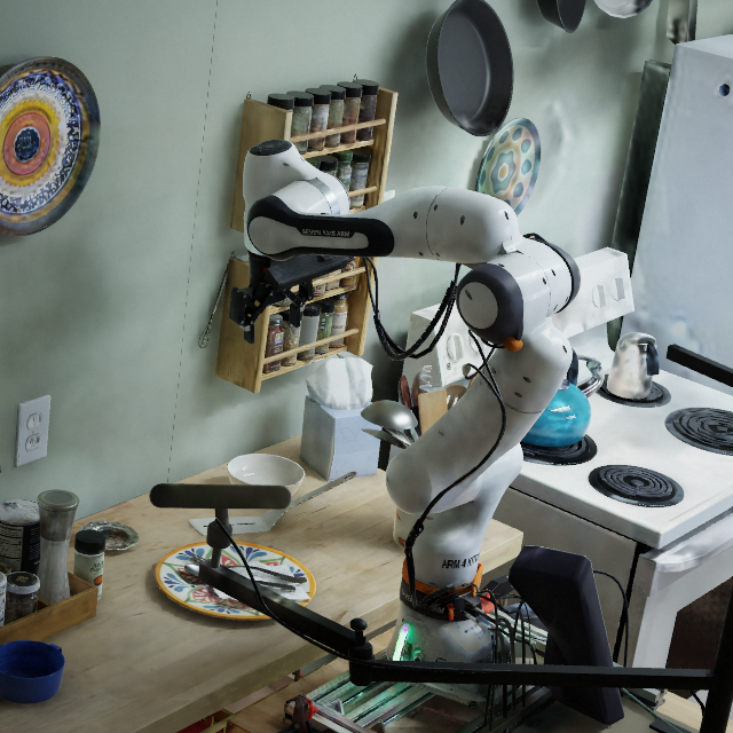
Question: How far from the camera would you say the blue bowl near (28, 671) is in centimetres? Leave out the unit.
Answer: 276

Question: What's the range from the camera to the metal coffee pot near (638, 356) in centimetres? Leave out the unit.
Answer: 407

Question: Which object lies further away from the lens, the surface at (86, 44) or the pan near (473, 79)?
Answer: pan near (473, 79)

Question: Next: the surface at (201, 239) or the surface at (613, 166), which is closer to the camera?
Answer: surface at (201, 239)

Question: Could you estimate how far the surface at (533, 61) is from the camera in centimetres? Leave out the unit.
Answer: 398

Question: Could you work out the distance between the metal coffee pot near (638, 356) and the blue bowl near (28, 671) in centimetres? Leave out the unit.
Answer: 177

